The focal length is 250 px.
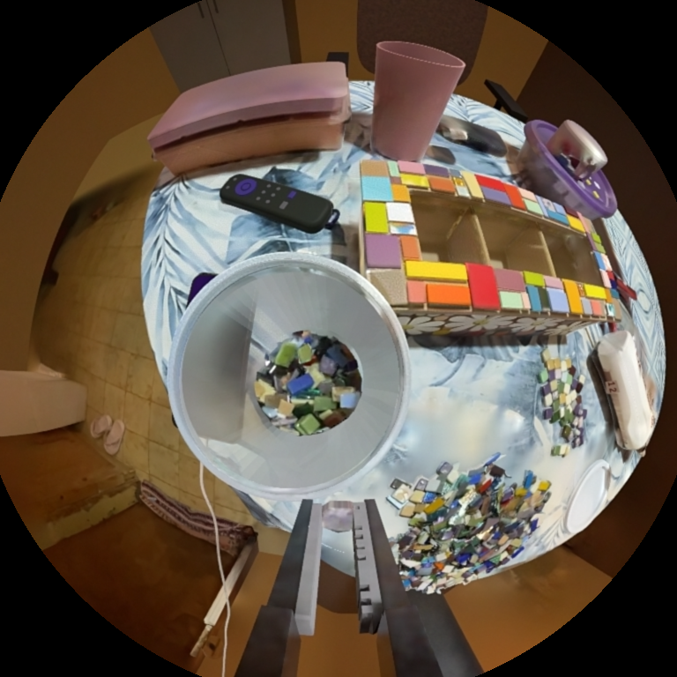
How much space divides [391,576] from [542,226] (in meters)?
0.310

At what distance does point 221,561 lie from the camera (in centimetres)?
62.5

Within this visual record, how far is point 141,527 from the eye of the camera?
0.671 meters

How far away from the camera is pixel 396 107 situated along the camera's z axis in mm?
172

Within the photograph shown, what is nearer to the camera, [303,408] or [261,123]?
[303,408]

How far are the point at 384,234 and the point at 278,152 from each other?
0.776 feet

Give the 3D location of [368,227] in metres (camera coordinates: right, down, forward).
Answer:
(0.018, -0.067, 0.141)

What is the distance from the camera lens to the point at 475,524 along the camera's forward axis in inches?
7.14

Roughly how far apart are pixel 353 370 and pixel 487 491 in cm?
19.6

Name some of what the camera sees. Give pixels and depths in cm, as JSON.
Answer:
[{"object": "pink box", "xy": [252, 123], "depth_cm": 20.3}, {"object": "white round lid", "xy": [581, 486], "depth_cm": 18.3}, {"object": "pale tile", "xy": [342, 521], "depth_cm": 6.6}, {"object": "white glue bottle", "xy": [617, 357], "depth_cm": 16.7}, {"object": "mosaic wooden box", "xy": [420, 227], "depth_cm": 22.7}]

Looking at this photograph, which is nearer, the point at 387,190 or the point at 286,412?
the point at 387,190

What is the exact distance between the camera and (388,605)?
29 mm

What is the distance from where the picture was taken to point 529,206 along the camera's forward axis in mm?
156

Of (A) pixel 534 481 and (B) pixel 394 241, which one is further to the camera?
(A) pixel 534 481

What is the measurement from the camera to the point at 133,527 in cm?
64.5

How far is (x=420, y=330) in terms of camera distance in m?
0.204

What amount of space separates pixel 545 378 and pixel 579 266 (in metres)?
0.141

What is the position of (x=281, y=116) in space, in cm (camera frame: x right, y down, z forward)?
(-6.4, -24.8, 19.9)
